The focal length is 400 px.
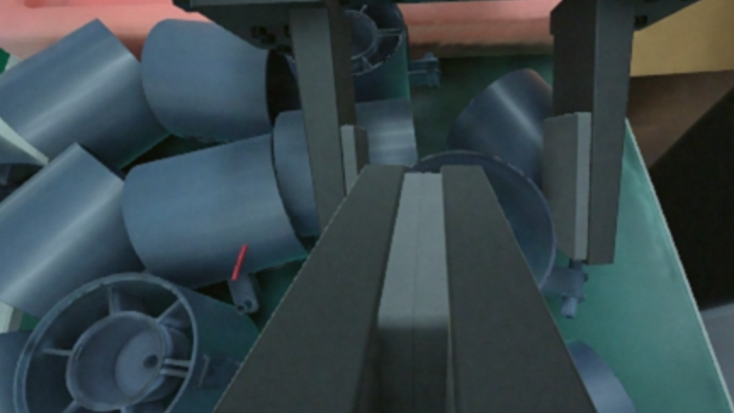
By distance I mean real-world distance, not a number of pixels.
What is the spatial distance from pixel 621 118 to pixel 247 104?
144 millimetres

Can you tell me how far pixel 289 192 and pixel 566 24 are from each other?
0.348ft

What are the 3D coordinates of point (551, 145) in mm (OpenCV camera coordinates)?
(53, -17, 106)

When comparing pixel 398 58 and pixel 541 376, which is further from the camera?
pixel 398 58

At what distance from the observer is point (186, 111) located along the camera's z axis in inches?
7.42

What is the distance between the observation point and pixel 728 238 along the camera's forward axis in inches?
11.52

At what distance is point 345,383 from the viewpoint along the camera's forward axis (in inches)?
0.98

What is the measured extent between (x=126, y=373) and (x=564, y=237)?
0.498 ft

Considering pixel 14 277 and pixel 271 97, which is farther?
pixel 271 97

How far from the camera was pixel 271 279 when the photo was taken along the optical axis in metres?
0.191

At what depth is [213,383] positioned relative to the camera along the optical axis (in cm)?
13.8

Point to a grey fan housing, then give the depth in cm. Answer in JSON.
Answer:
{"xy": [89, 349], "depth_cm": 14.2}

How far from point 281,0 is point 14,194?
0.450 feet

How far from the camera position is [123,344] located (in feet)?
0.503

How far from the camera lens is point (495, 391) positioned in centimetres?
2.3

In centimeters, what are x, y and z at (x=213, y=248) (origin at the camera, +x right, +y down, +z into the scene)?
(-5.3, 1.6, 15.4)

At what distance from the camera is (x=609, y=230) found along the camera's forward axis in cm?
8.9

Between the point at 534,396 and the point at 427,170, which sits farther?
the point at 427,170
